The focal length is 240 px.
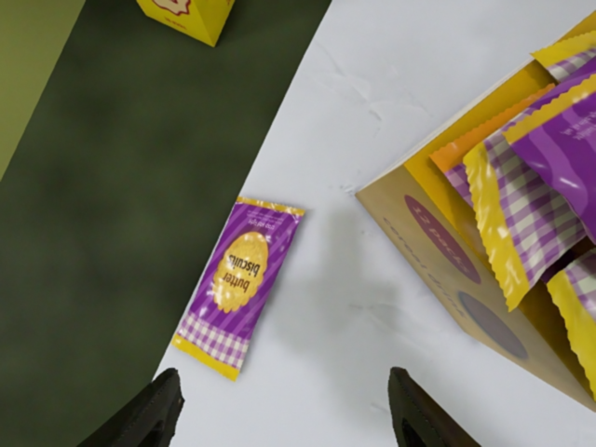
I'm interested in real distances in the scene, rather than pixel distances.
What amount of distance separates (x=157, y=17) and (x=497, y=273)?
38.9 centimetres

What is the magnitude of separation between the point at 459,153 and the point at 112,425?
0.181 metres

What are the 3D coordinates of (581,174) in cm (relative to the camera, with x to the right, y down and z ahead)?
(10.5, -1.8, 8.8)

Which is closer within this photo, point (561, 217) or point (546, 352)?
point (561, 217)

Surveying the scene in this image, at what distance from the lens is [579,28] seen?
0.144 metres

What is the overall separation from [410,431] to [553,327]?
0.130 m

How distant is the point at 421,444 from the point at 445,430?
2.2 centimetres

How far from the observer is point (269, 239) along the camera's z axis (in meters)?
0.246

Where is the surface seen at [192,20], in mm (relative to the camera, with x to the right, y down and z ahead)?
(-108, -208, 243)

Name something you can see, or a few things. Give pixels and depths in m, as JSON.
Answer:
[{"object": "purple biscuit bag", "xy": [231, 287], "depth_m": 0.240}]

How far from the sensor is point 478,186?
114mm

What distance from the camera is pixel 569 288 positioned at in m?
0.112

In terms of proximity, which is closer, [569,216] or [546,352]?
[569,216]

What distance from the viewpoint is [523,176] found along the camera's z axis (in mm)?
108

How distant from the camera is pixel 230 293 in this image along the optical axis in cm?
24.0

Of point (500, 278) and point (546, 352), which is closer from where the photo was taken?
point (500, 278)

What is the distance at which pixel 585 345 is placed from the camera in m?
0.110

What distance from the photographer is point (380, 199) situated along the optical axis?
209mm
